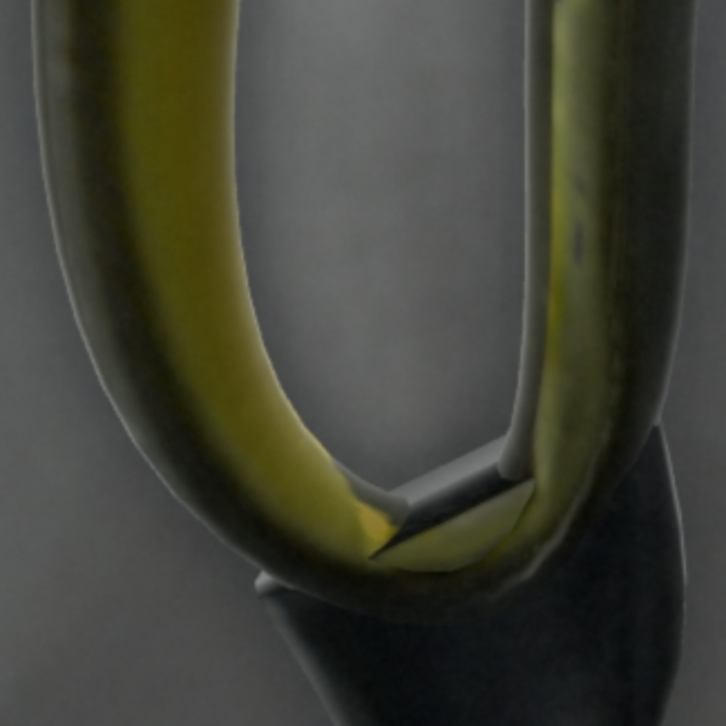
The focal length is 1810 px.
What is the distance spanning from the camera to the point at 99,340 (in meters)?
0.098

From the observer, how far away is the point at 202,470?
3.87 inches

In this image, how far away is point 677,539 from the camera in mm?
101

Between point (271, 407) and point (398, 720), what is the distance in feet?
0.063

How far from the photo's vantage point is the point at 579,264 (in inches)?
3.75

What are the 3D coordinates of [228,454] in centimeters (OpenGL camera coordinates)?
(-0.7, -0.5, -9.8)

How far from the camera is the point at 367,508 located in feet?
0.337

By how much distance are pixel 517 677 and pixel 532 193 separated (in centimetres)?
2.7

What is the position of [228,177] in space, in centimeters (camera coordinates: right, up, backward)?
(-0.7, 1.0, -10.0)

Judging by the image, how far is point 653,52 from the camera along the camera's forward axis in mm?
93

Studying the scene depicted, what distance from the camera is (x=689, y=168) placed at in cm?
9.7

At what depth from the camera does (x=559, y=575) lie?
0.326ft

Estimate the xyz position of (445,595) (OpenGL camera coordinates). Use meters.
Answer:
(0.005, -0.013, -0.099)

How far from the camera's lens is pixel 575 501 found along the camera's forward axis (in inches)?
3.85
